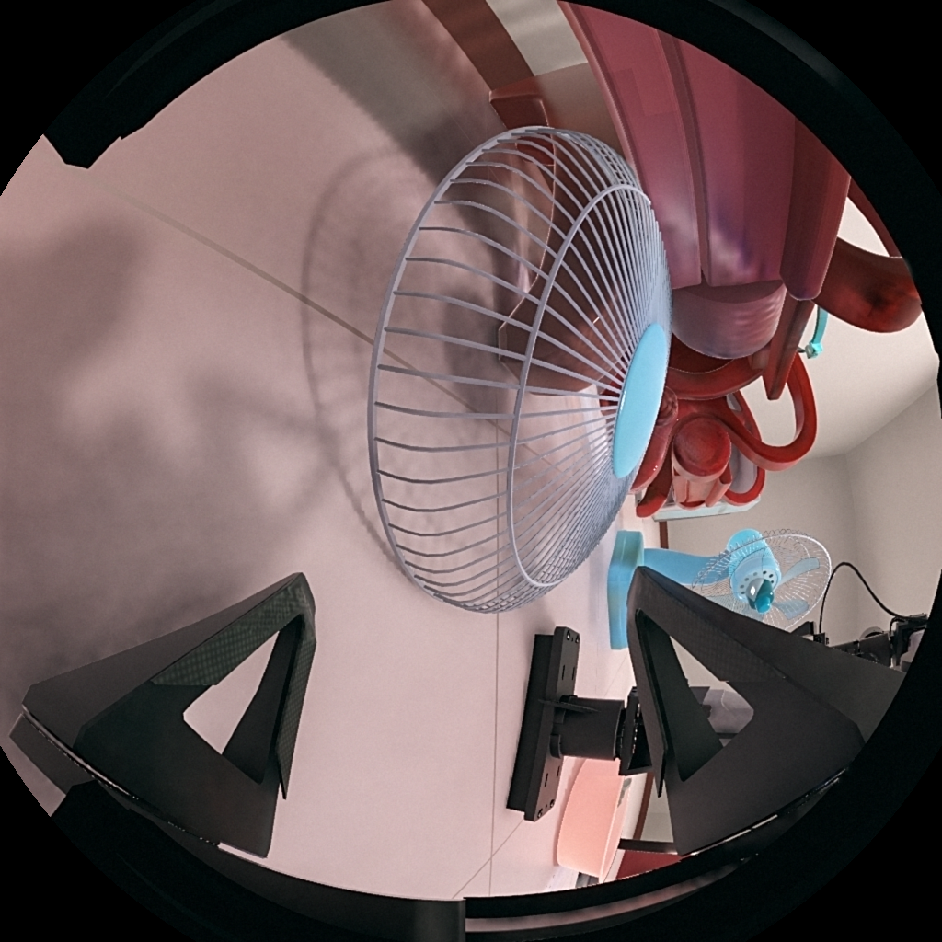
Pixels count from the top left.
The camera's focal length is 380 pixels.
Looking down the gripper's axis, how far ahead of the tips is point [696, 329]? 0.238 meters
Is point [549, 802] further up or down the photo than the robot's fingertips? down
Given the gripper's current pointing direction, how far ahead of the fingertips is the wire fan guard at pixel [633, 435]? 0.129 meters
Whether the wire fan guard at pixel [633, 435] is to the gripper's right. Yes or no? yes
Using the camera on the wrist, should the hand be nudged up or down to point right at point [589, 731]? down
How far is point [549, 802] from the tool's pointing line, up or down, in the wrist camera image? down by 0.337 meters
